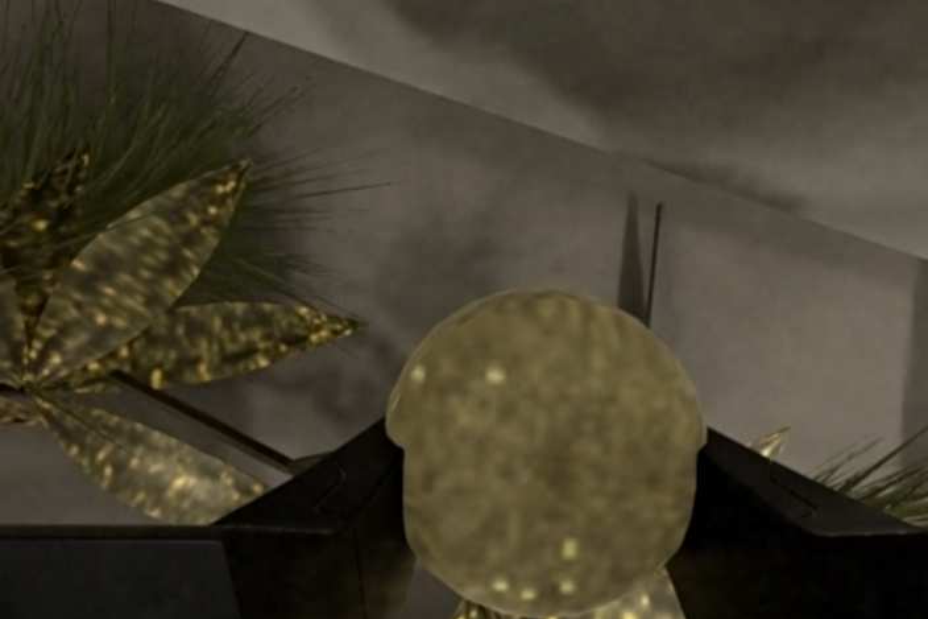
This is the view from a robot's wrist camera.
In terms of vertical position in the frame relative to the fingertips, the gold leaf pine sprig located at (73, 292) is further up.
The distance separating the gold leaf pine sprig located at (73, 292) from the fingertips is 11.7 centimetres.
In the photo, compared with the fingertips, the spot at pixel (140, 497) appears lower.
